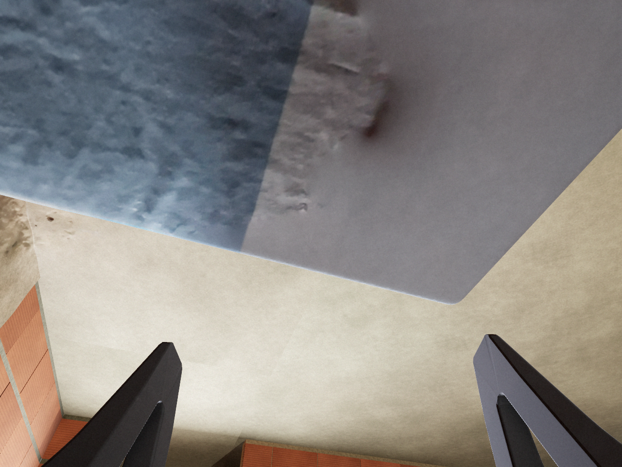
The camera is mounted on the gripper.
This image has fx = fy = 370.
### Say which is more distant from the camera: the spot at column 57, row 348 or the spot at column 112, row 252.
The spot at column 57, row 348.

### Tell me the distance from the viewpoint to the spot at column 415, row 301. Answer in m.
Approximately 1.4 m.

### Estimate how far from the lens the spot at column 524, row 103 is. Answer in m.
Approximately 0.2 m.

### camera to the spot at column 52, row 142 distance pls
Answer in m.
Approximately 0.2 m.

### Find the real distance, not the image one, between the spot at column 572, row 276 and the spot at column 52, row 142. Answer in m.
Approximately 1.6 m.

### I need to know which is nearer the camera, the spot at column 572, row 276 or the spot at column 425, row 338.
The spot at column 572, row 276.

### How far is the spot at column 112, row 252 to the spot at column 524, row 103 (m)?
Approximately 1.4 m.

